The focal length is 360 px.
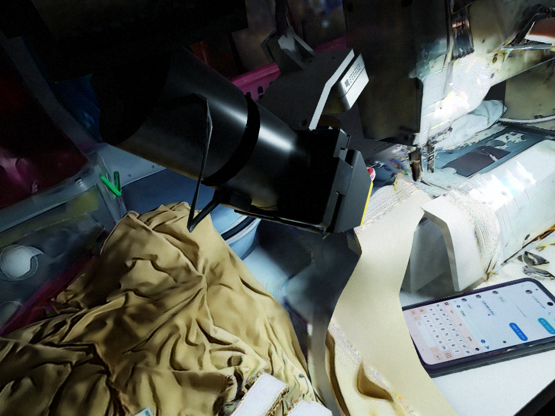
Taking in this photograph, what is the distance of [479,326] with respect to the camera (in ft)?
1.204

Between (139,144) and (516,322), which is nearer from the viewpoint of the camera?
(139,144)

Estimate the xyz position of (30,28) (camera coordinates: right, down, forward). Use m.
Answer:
(-0.082, -0.059, 0.119)

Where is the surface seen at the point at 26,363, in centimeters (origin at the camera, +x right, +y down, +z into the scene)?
(-24.8, 15.4, 35.7)

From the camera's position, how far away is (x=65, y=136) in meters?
0.462

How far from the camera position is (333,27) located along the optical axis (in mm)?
469

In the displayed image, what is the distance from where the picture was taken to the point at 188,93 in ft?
0.507

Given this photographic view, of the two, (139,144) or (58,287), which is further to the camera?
(58,287)

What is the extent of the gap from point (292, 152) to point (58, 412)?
1.063 ft

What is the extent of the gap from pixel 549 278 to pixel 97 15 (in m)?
0.484

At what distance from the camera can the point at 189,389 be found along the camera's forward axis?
0.333 meters

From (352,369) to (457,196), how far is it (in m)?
0.208

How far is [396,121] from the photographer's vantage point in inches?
13.87

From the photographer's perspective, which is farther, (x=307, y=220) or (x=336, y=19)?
(x=336, y=19)

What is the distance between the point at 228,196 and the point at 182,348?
245 mm

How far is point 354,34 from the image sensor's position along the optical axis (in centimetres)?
33.4

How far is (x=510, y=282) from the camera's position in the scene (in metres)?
0.402
